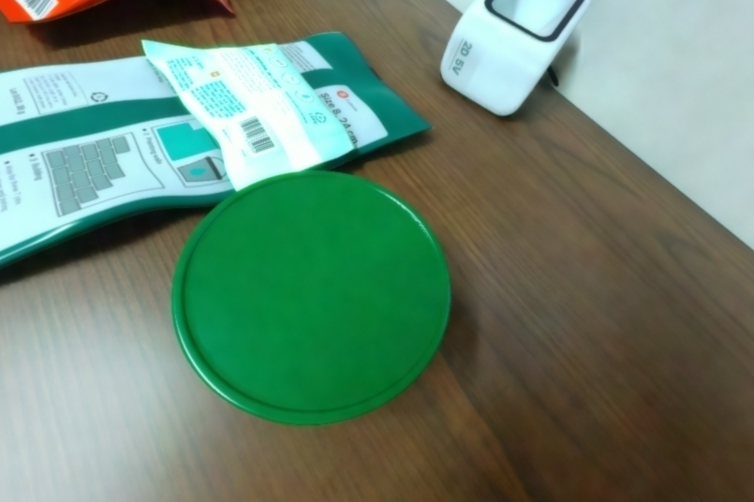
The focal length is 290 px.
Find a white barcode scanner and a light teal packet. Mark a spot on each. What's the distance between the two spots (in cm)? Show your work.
White barcode scanner: pixel (520, 20), depth: about 30.3 cm
Light teal packet: pixel (264, 130), depth: about 16.6 cm
Offset across the image: about 26.5 cm
Depth offset = 30.3 - 16.6 = 13.7 cm
Straight-line distance = sqrt(offset across the image^2 + depth offset^2) = sqrt(26.5^2 + 13.7^2) = 29.8 cm
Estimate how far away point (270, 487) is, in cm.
11.3
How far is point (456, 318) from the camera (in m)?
0.169
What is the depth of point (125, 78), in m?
0.181
